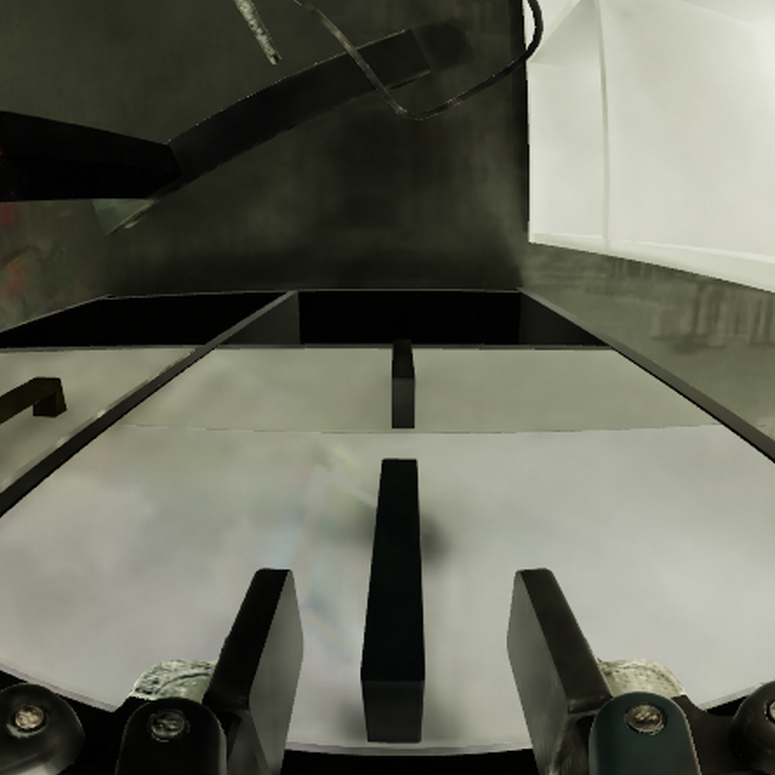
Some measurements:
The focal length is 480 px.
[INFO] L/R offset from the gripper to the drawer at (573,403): 10.1 cm right
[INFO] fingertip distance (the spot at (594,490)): 11.7 cm
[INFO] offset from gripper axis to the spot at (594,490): 7.6 cm right, then 1.4 cm down
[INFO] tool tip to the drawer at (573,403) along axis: 18.3 cm
